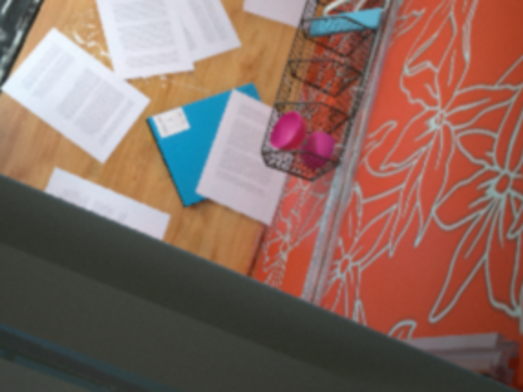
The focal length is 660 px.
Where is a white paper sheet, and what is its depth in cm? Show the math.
Location: (46, 72)
Opposite edges: (27, 58), (126, 131)
Size in pixels = √((126 - 27)² + (131 - 58)²) = 123 px
True size ≈ 29.2 cm
Depth = focal length × true size / size in pixels = 660 × 29.2 / 123 = 156.7 cm
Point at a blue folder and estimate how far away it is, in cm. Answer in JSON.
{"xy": [180, 152], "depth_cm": 162.7}
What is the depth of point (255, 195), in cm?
166.3
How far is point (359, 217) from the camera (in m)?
1.217
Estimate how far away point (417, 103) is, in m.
1.172
